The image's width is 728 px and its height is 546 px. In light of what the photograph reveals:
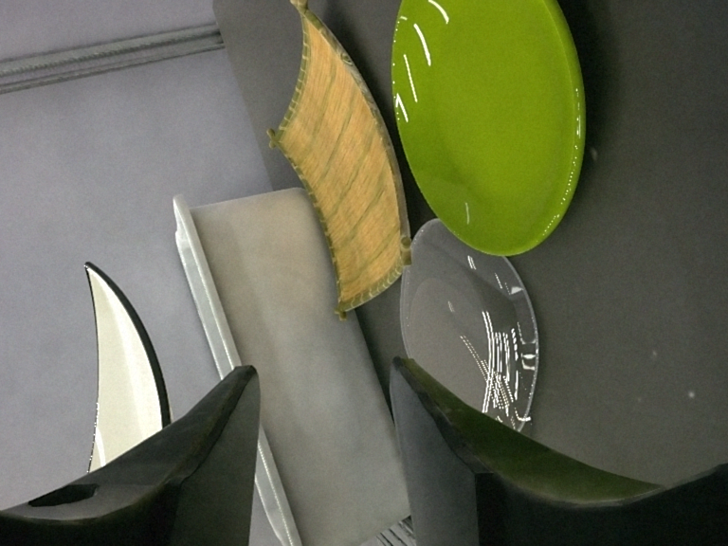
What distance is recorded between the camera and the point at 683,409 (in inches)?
9.77

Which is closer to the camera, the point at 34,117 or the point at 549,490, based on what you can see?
the point at 549,490

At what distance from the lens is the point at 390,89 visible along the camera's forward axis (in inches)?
15.51

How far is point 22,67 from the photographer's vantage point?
2.440 feet

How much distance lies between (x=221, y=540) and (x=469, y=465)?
0.047 m

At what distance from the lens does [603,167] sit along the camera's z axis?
0.807ft

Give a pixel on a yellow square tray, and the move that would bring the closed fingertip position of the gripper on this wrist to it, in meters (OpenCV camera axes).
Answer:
(344, 160), offset (-0.008, -0.120, 0.356)

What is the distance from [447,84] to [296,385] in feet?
1.140

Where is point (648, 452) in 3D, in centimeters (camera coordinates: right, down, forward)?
(13.3, 8.5, 27.5)

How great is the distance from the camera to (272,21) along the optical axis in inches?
22.68

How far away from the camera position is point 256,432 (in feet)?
0.451

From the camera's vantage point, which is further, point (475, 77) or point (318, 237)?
point (318, 237)

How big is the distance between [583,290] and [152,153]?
0.724m

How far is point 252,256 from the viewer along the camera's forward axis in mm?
568

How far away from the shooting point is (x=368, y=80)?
0.420m

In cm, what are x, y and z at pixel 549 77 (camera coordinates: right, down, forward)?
(7.9, -8.4, 25.0)

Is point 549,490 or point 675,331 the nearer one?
point 549,490

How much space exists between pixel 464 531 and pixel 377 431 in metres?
0.522

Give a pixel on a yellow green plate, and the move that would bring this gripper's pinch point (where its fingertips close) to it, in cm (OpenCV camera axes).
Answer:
(514, 100), offset (8.1, -10.3, 13.5)
